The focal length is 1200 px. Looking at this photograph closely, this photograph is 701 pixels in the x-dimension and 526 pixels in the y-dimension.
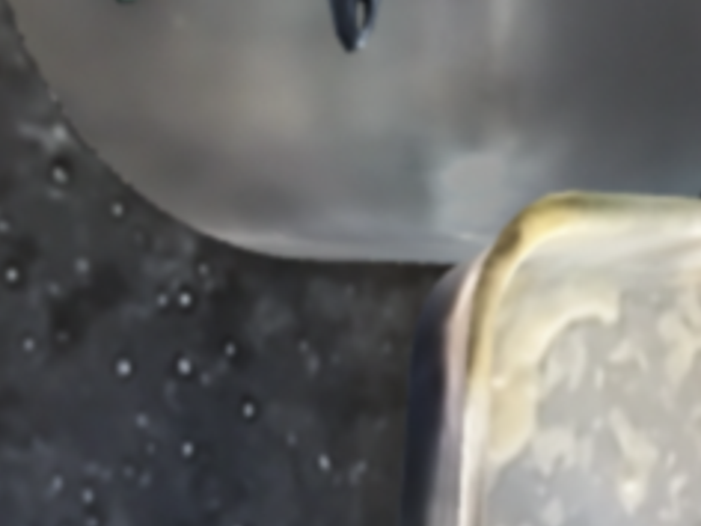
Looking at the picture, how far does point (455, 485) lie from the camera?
0.870ft

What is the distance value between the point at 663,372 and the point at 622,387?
0.018m

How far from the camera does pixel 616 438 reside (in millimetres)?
331

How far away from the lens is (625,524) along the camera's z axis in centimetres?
33.2

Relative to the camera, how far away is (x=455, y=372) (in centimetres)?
27.1

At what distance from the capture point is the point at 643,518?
1.104 feet

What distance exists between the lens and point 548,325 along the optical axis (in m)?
0.316

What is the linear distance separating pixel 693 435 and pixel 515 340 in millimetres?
77

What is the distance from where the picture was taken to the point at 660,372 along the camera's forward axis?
1.123 feet

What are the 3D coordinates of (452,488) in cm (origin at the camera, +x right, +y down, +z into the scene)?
(2.3, 5.0, 26.7)

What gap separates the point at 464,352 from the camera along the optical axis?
26.8 centimetres

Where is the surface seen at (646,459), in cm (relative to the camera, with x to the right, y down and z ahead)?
(8.4, 5.5, 33.8)

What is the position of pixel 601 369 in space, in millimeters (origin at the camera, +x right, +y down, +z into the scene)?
(69, 29, 328)

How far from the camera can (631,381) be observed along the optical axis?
33.5 cm
